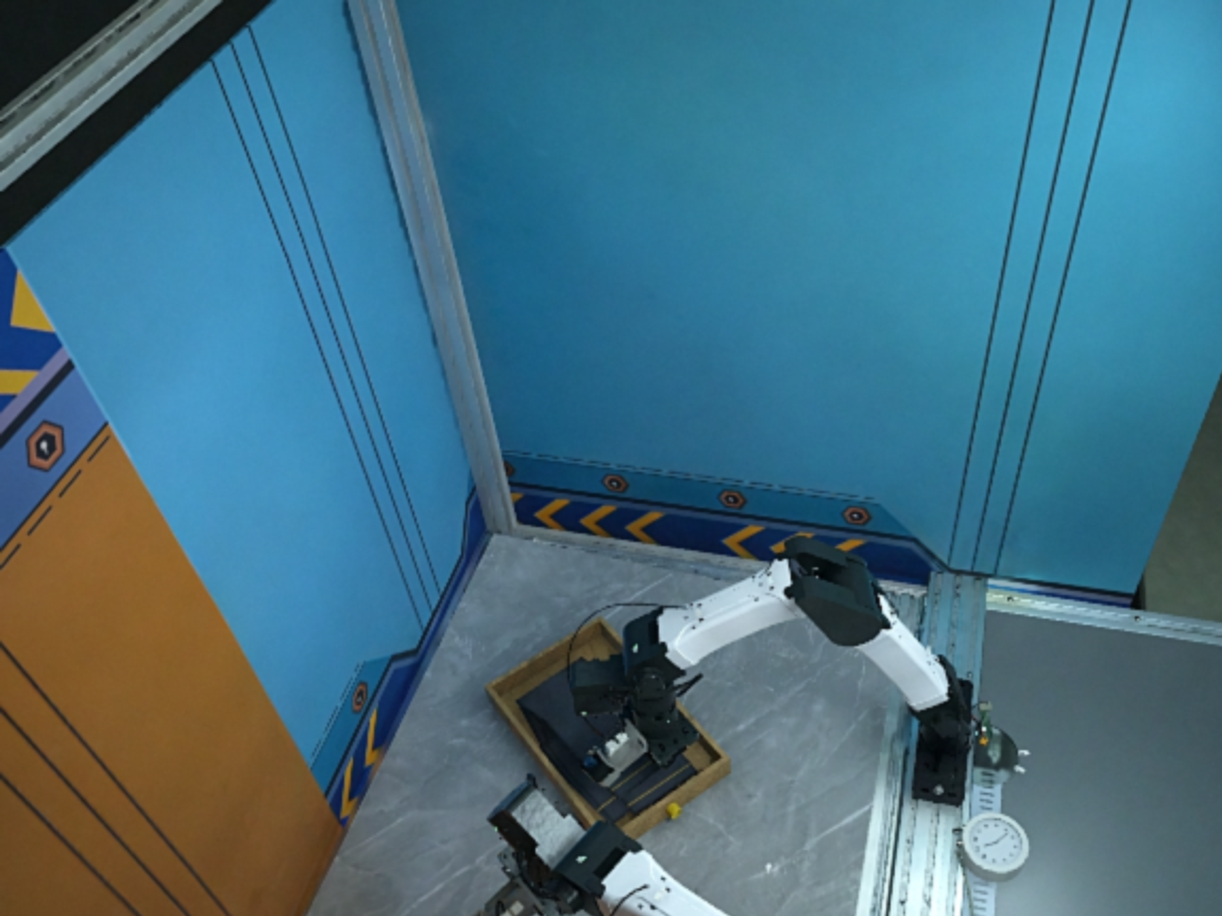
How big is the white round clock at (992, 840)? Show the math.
Real size ~ 8.9 cm
Endpoints: (992, 811), (992, 881)
Apparent size = 881 - 811 = 70 px
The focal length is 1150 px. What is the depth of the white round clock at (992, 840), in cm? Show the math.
Distance = focal length * real size / apparent size = 1150 * 8.9 / 70 = 146.2 cm
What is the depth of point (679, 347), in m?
1.610
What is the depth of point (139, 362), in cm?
106.3
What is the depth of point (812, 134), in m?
1.324
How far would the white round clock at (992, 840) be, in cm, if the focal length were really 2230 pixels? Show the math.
Distance = focal length * real size / apparent size = 2230 * 8.9 / 70 = 283.5 cm
